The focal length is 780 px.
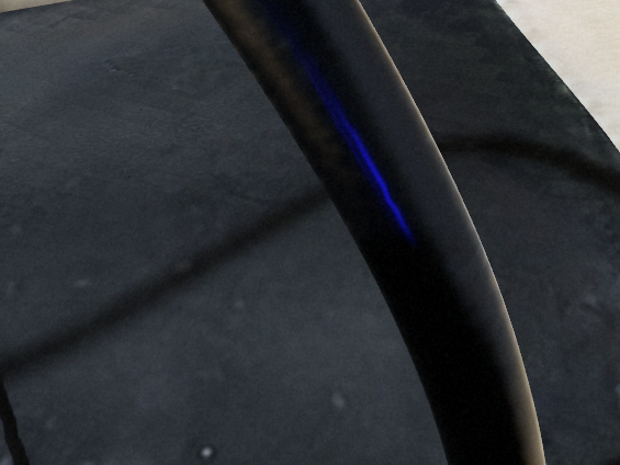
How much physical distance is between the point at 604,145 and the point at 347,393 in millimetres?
128

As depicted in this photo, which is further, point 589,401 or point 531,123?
point 531,123

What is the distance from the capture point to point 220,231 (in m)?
0.261

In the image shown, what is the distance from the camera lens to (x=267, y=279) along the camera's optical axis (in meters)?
0.247

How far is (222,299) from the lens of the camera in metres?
0.244

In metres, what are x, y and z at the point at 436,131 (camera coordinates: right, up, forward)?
(0.047, 0.038, 0.289)

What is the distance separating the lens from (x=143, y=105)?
1.084 feet

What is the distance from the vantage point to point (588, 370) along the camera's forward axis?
0.729 ft

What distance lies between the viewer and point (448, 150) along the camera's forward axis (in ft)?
0.912

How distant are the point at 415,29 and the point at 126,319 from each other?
7.59 inches

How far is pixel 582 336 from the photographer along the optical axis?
23.0 cm

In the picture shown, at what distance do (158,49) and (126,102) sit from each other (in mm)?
46

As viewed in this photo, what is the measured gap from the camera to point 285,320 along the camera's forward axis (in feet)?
0.790

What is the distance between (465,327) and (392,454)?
0.174 meters

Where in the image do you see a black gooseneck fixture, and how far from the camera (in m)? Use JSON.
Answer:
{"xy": [461, 350], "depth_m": 0.049}

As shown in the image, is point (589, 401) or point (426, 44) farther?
point (426, 44)

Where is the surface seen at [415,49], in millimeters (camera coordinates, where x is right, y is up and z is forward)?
(46, 80, 339)

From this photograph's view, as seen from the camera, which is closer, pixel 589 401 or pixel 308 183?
pixel 589 401
